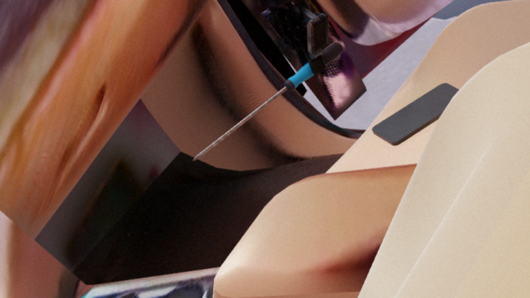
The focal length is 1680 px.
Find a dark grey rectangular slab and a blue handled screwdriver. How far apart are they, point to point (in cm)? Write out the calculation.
Dark grey rectangular slab: pixel (410, 118), depth ≈ 219.1 cm
Blue handled screwdriver: pixel (302, 76), depth ≈ 243.2 cm
Difference in the image plane ≈ 15.1 cm
Depth difference = 243.2 - 219.1 = 24.1 cm
Straight-line distance = √(difference in the image plane² + depth difference²) = √(15.1² + 24.1²) = 28.4 cm
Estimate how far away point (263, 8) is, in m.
2.897
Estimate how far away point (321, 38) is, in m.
2.386
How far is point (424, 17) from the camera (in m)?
2.893
